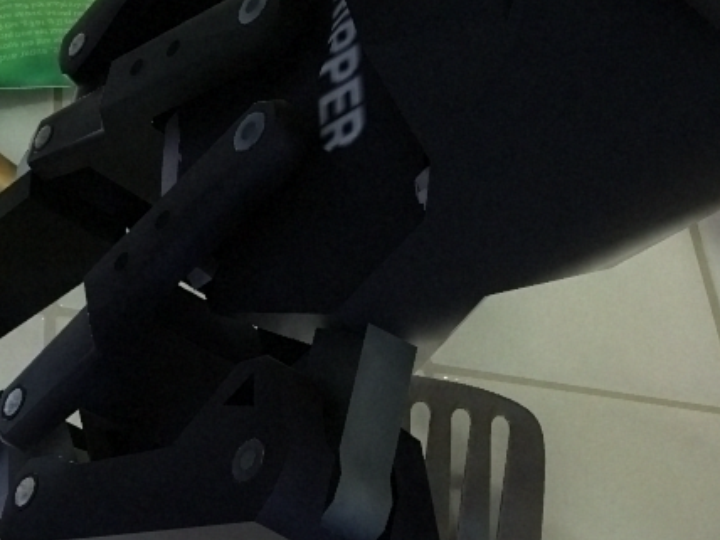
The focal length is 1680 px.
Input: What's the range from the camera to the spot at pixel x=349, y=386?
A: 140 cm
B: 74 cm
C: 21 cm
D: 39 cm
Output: C
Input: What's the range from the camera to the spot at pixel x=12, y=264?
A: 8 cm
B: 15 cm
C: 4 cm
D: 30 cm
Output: D
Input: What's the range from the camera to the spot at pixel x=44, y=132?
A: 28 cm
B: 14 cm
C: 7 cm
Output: A
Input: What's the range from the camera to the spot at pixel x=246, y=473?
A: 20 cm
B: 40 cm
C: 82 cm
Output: A
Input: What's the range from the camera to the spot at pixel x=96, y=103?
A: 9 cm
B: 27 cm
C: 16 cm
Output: B
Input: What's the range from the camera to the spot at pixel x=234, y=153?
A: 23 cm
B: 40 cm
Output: A
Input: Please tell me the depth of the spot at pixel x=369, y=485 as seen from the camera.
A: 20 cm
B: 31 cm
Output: A
